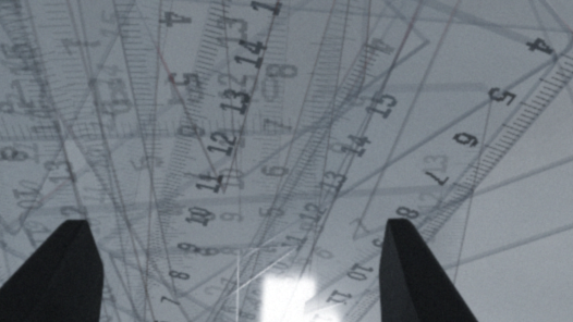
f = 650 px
quick q: the spot at pixel x=65, y=312 under 10 centimeters from the cam? Answer yes or no.
Yes
I want to know how far the clear set square near x=134, y=95 is from the camera. (in centimetres)
8.4 centimeters
I want to know how far the spot at pixel x=43, y=277 is from the camera. (in centimetres)
8.0 centimeters
